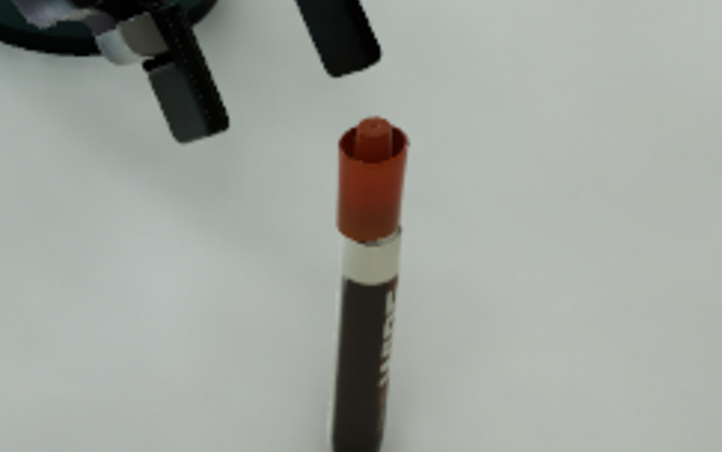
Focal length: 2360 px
Depth reading at point [643, 301]?
A) 77.1 cm
B) 24.1 cm
C) 43.1 cm
D) 137.9 cm
A)

I want to know how far point [714, 301] is from the camera.
A) 77.3 cm
B) 111.9 cm
C) 36.9 cm
D) 53.4 cm
A)

Checking: how far is point [167, 316] from my camera right now?
A) 37.0 cm
B) 75.4 cm
B)

Is the marker @ [375, 313] more than 30 cm from where the picture was taken?
A) Yes
B) No
A)

How far from the camera would you say point [664, 212] is?
A) 304.4 cm
B) 156.7 cm
C) 80.7 cm
D) 41.6 cm
C)

the depth at point [194, 316]?
A) 75.5 cm
B) 128.1 cm
A)

Please compute the straight-line distance between point [248, 43] and the marker @ [375, 313].
A) 31.7 cm
B) 22.6 cm
C) 44.4 cm
B)

how far point [233, 126] from point [194, 316]
A) 10.0 cm
B) 19.0 cm
A)

